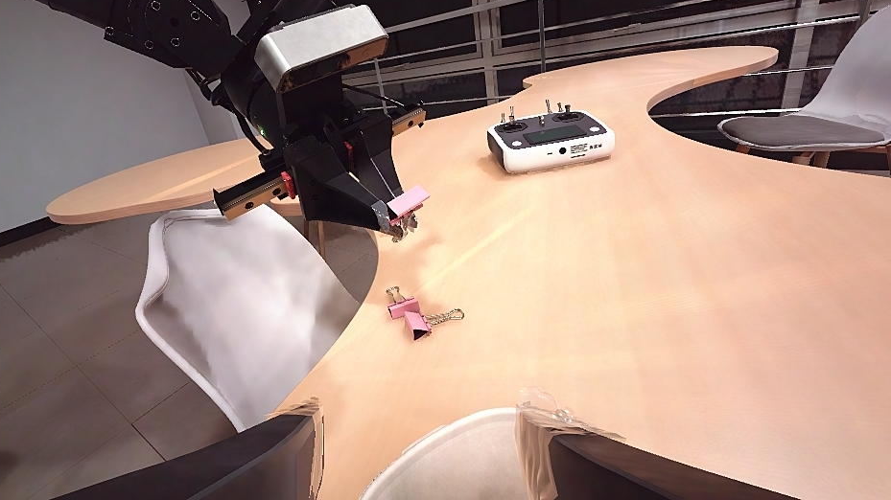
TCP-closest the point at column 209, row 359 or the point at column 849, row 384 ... The point at column 849, row 384.
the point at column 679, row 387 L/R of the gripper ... Right.
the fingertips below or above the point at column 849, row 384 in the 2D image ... Below.
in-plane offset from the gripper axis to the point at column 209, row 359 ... Left: 7.7 inches, down: 3.0 inches.
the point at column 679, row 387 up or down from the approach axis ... Down.
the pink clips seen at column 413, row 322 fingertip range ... 9.9 inches.
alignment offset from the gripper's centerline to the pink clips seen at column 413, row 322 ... Right: 0.3 inches, down: 1.0 inches.
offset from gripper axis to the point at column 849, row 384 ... Right: 9.5 inches, down: 1.5 inches.
